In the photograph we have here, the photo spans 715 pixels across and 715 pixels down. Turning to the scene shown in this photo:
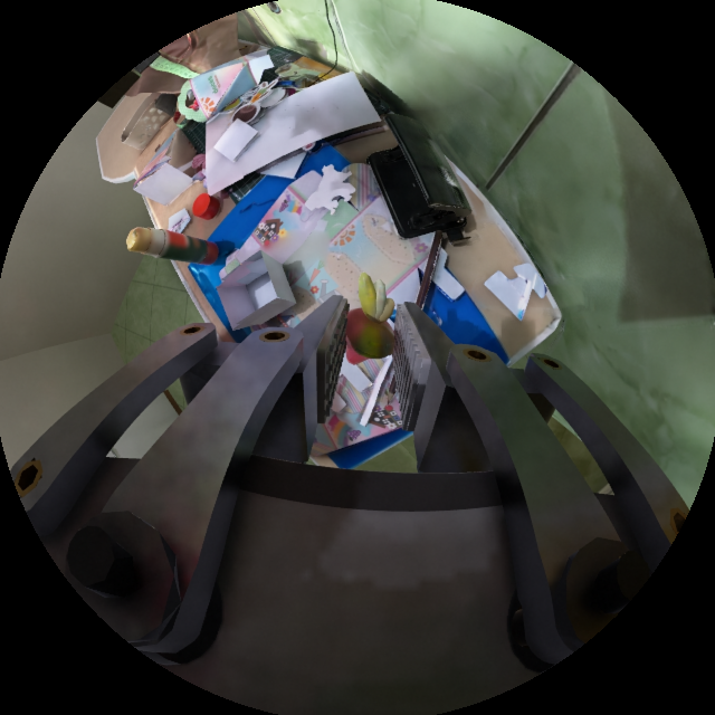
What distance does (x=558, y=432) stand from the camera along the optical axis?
1.24 m

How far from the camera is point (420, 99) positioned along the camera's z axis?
6.18 inches

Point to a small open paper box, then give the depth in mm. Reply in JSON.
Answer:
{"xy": [256, 303], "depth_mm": 255}

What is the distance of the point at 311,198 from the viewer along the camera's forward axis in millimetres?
227

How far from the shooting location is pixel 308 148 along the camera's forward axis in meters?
0.21

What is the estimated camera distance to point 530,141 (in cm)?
10.5

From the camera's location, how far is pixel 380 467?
4.818 feet

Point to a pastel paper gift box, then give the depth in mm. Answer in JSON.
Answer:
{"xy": [207, 114], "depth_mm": 189}

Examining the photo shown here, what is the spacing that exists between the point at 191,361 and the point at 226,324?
277 mm

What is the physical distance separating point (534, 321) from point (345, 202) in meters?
0.24

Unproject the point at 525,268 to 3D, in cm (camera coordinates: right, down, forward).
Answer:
(17.8, -9.4, 21.4)

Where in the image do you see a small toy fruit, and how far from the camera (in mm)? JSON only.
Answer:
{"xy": [371, 317], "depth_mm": 100}

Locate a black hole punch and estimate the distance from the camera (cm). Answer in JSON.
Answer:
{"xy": [415, 201], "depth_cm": 21.0}

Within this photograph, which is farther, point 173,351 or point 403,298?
point 403,298

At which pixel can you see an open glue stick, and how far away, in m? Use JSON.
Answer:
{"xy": [198, 248], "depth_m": 0.222}

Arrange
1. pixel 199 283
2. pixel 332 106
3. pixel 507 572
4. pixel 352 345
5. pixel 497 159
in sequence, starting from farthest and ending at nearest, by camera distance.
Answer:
pixel 199 283, pixel 332 106, pixel 497 159, pixel 352 345, pixel 507 572

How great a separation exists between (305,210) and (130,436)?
1.82 m

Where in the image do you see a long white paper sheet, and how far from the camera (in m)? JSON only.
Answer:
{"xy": [353, 106], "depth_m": 0.181}

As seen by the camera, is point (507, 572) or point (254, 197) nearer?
point (507, 572)

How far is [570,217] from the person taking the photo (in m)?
0.13

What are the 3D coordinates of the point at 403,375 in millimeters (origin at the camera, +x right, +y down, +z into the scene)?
(13, 5, 72)

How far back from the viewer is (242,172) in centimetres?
22.0

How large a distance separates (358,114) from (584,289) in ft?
0.97
